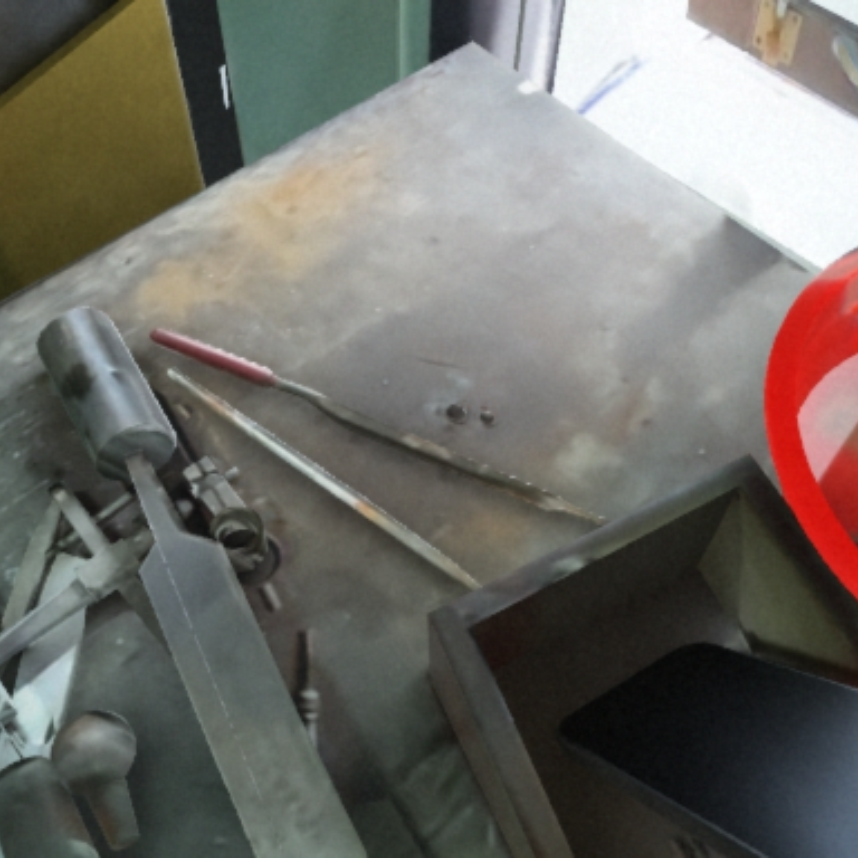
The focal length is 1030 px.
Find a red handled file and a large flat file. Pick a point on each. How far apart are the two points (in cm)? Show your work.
Red handled file: pixel (229, 360), depth ≈ 41.4 cm
Large flat file: pixel (251, 700), depth ≈ 31.3 cm
Difference across the image ≈ 11.2 cm
Depth difference = 41.4 − 31.3 = 10.1 cm
Distance = √(difference across the image² + depth difference²) = √(11.2² + 10.1²) = 15.1 cm
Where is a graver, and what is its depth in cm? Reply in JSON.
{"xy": [81, 749], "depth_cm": 31.8}
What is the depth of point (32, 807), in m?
0.304
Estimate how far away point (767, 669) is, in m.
0.299
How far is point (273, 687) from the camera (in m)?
0.316
